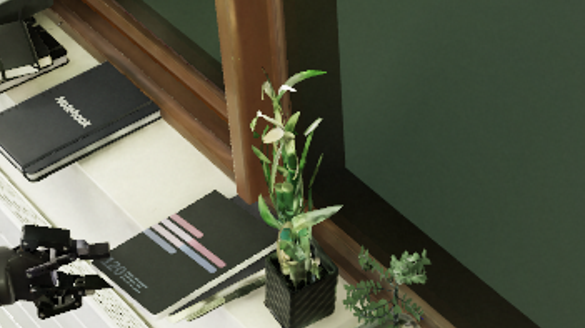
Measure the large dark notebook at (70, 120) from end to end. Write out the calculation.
Real span: about 20.9 cm
Endpoints: (3, 154), (136, 88)
Span in the image = sqrt((136 - 3)^2 + (154 - 88)^2) = 148 px
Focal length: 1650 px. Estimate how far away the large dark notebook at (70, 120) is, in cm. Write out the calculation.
Depth = focal length * real span / span in the image = 1650 * 20.9 / 148 = 233.0 cm
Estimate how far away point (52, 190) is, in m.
2.301
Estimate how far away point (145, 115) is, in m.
2.199
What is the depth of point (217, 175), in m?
2.114
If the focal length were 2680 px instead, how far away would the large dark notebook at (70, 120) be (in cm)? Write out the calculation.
Depth = focal length * real span / span in the image = 2680 * 20.9 / 148 = 378.5 cm
